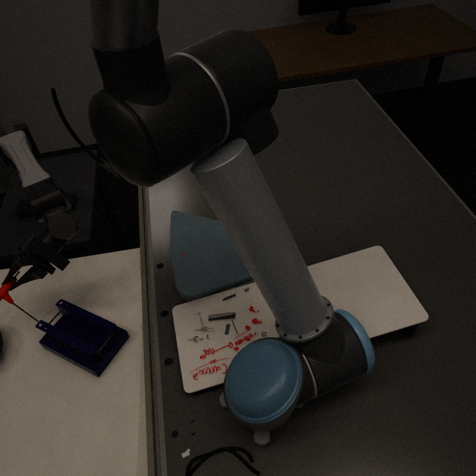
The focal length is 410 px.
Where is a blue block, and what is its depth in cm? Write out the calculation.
Position in the image: (74, 323)
Opposite edges: (66, 360), (92, 313)
Size in pixels = sqrt((92 - 66)^2 + (360 - 313)^2) = 54 px
Real size: about 12.9 cm
Depth = focal length * real size / size in pixels = 410 * 12.9 / 54 = 97.9 cm
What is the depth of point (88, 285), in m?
1.192
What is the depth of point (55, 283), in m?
1.207
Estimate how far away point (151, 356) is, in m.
0.991
